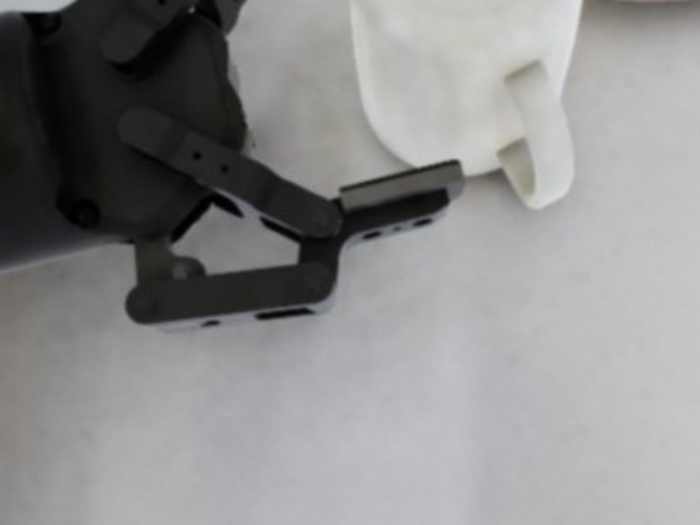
[request] What's the depth of pixel (x=646, y=309) in this frame? A rough figure will do.
[reply] 26 centimeters
[request] What's the depth of pixel (x=325, y=76) in this frame? A rough figure will do.
[reply] 29 centimeters
[request] What's the depth of pixel (x=467, y=74) in this frame? A rough figure will do.
[reply] 20 centimeters
[request] What's the depth of pixel (x=186, y=125) in this frame? A rough figure will do.
[reply] 22 centimeters
